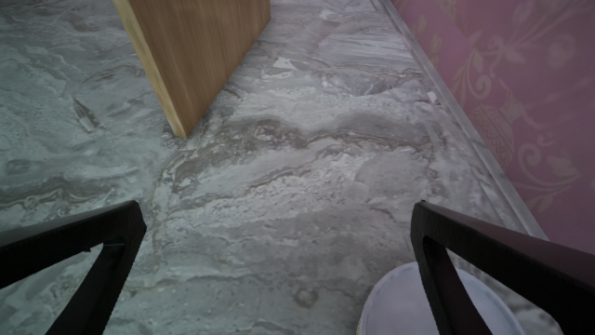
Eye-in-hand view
What's the along-axis gap between the gripper tips and pixel (85, 205)? 8.9 centimetres
Please report the distance between the fingertips and pixel (575, 137). 25.5 centimetres
is pixel (85, 205) on the gripper's right side no
What side-to-side motion aligns the claw with pixel (45, 200)? 17.3 centimetres to the left
Along the line the hand is pointing, how far ahead of the fingertips does pixel (45, 200) lie? 9.1 centimetres
